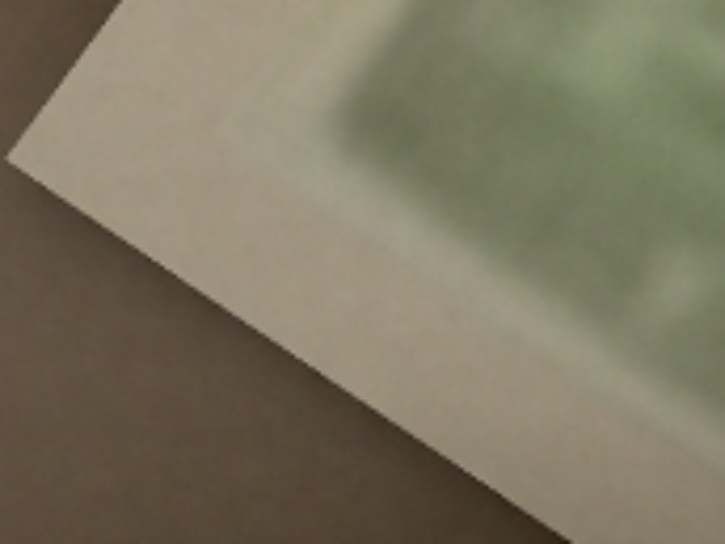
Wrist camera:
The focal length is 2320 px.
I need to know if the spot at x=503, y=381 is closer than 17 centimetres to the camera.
Yes
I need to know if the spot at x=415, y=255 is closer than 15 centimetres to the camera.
Yes
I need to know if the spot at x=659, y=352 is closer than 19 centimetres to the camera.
Yes
